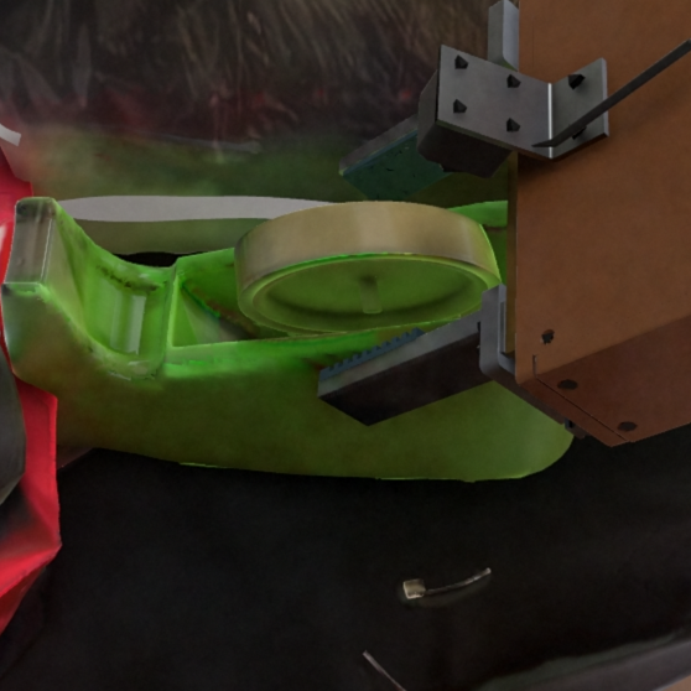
Between point column 422, row 388 and point column 221, row 112, which is at greater depth?
point column 221, row 112

Give me the range from the camera to point column 146, row 84.
approximately 0.485 metres

Range to point column 84, row 328?
approximately 0.445 metres

Given point column 197, row 354 and point column 647, row 97, return the one closer to the camera.
point column 647, row 97

Can you measure point column 221, row 112 to point column 84, row 328?
approximately 0.098 metres

At what distance from the camera does point column 45, row 328 appear?
approximately 0.431 metres

How far is it from point column 422, row 388 over to point column 45, row 328?
approximately 0.124 metres

